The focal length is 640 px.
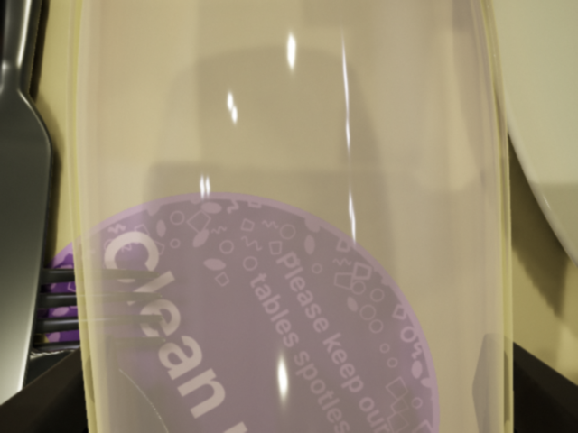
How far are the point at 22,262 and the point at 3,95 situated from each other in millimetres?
45

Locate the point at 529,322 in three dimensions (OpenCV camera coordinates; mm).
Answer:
(68, 30, 181)

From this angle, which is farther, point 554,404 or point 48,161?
point 48,161

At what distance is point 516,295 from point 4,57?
0.154 m

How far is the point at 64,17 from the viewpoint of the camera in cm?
17.7

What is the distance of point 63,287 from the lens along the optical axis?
0.179m

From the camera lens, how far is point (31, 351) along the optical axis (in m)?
0.170

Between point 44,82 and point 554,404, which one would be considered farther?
point 44,82

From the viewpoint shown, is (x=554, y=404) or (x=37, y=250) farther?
(x=37, y=250)

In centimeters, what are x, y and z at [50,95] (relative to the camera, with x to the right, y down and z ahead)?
(-6.6, -3.4, 17.7)

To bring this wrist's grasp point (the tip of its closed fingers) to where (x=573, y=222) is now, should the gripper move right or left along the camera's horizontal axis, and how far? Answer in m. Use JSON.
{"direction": "right", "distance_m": 0.068}

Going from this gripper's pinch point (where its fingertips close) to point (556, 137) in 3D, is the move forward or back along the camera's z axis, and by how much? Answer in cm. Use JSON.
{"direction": "forward", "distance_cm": 4.2}

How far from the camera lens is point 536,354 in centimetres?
18.2

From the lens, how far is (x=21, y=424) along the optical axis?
0.257 feet

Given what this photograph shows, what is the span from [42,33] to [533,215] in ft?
0.478

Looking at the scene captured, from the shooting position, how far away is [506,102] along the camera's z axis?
15.5 cm

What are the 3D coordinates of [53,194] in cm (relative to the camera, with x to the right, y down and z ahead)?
(-6.5, -0.6, 17.8)

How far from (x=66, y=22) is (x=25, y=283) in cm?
7.2

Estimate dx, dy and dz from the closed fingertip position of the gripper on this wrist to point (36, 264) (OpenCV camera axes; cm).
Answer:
(-6.8, -1.3, 5.6)

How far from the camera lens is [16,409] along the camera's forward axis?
82mm

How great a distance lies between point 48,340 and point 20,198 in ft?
0.133

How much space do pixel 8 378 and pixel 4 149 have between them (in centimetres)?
6.1

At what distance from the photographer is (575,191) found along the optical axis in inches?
6.17

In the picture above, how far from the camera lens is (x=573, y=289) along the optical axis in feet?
0.595

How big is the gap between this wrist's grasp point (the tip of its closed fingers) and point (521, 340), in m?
0.093
